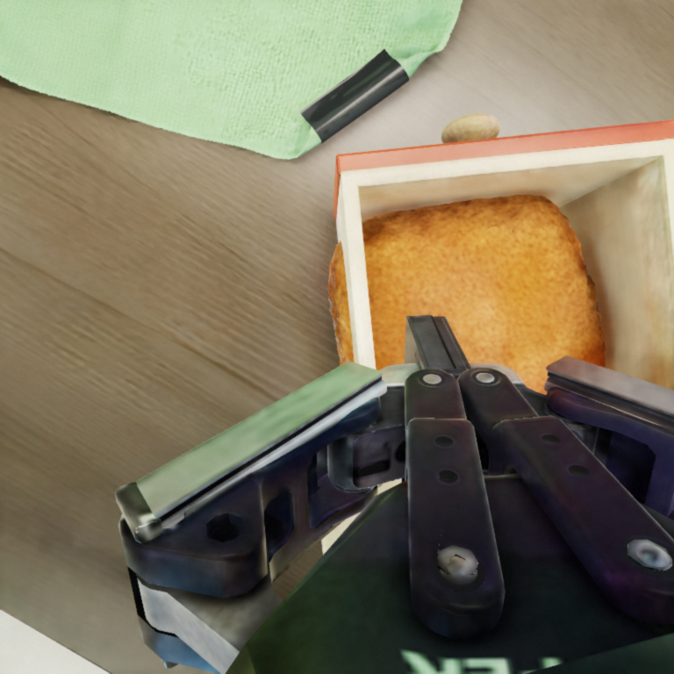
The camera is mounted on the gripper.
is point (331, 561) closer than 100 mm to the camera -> Yes.
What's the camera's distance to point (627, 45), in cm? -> 28.0
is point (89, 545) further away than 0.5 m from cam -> No.
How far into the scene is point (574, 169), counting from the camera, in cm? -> 19.9
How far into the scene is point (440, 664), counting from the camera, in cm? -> 7.0
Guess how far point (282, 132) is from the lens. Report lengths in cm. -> 27.5
